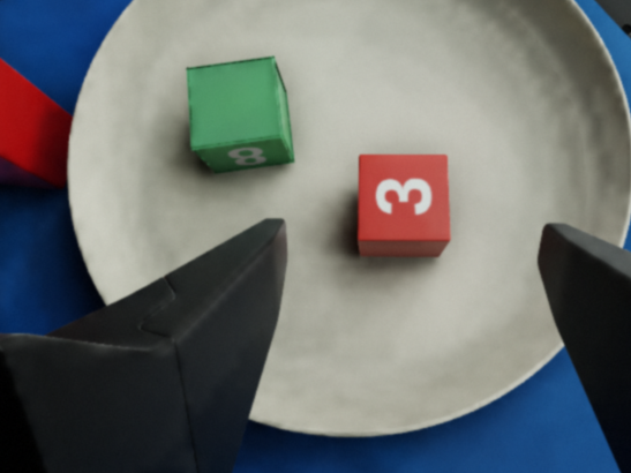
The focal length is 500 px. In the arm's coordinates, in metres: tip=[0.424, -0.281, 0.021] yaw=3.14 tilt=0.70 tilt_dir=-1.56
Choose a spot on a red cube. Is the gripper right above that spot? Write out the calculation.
Red cube: at (399, 192)
Spot straight below the gripper: (394, 283)
Gap right in the picture ≈ 0.000 m
Gap up in the picture ≈ 0.026 m
Picture right, in the arm's axes = (cos(yaw), sin(yaw)) = (cos(3.14), sin(3.14)) = (-1.000, 0.002)
Picture up, in the arm's axes = (-sin(yaw), cos(yaw)) = (-0.002, -1.000)
Move = gap right · picture right + gap up · picture up = 0.000 · (-1.000, 0.002) + 0.026 · (-0.002, -1.000) = (0.000, -0.026) m
Target = tip + move = (0.424, -0.281) + (0.000, -0.026) = (0.424, -0.307) m
Length of the move = √(0.000² + (-0.026)²) = 0.026 m
Lined up (within 0.02 m)? 0.026 ≥ 0.02, so no
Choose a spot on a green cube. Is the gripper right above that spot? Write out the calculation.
Green cube: at (255, 95)
Spot straight below the gripper: (394, 283)
Gap right in the picture ≈ -0.050 m
Gap up in the picture ≈ 0.062 m
Picture right, in the arm's axes = (cos(yaw), sin(yaw)) = (cos(3.14), sin(3.14)) = (-1.000, 0.002)
Picture up, in the arm's axes = (-sin(yaw), cos(yaw)) = (-0.002, -1.000)
Move = gap right · picture right + gap up · picture up = -0.050 · (-1.000, 0.002) + 0.062 · (-0.002, -1.000) = (0.050, -0.062) m
Target = tip + move = (0.424, -0.281) + (0.050, -0.062) = (0.474, -0.343) m
Length of the move = √(0.050² + (-0.062)²) = 0.080 m
Lined up (within 0.02 m)? 0.080 ≥ 0.02, so no
